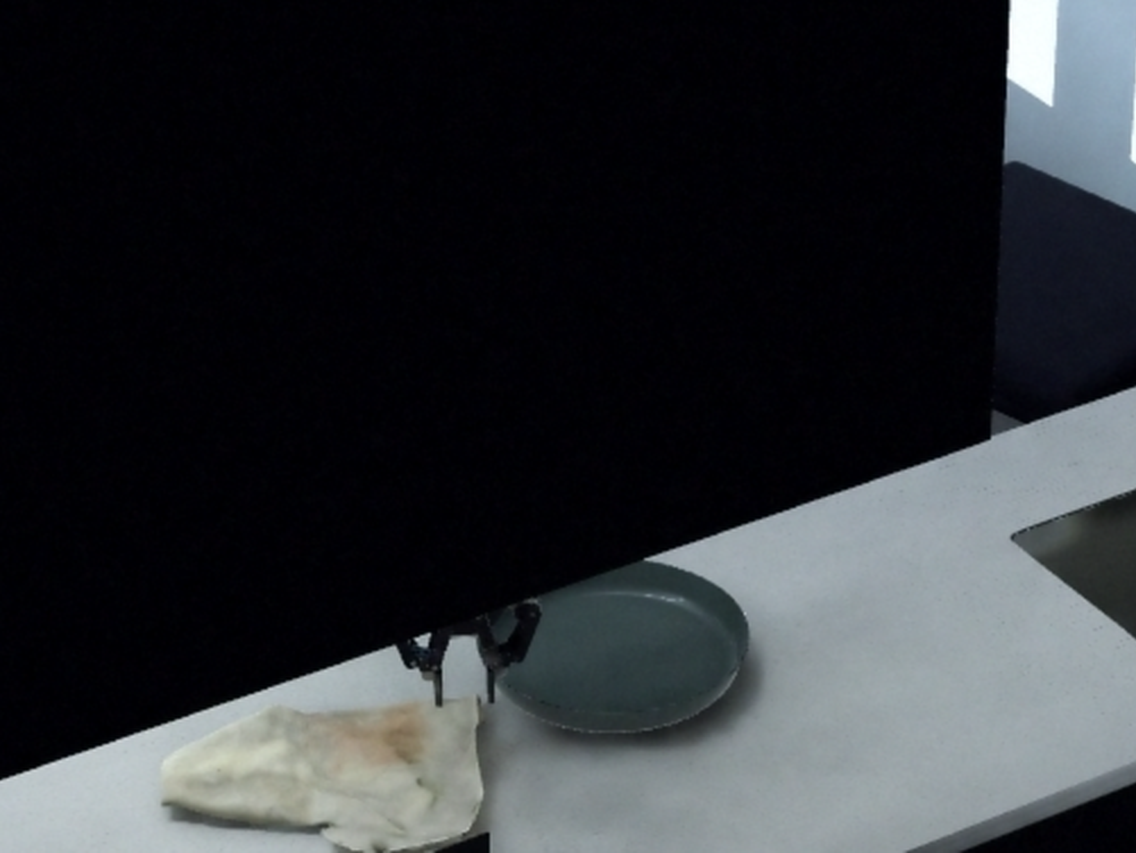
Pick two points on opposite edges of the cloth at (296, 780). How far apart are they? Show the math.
Real size ~ 28.0 cm
Edges: (161, 788), (480, 770)
Size in the image = sqrt((480 - 161)**2 + (788 - 770)**2) = 320 px
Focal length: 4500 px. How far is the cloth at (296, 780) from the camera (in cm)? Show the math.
Distance from the camera = focal length * real size / size in the image = 4500 * 28.0 / 320 = 393.8 cm
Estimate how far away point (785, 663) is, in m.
4.13
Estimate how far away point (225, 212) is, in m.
3.04
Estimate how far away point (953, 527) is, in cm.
432.9
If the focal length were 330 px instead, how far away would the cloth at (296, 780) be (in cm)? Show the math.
Distance from the camera = focal length * real size / size in the image = 330 * 28.0 / 320 = 28.9 cm
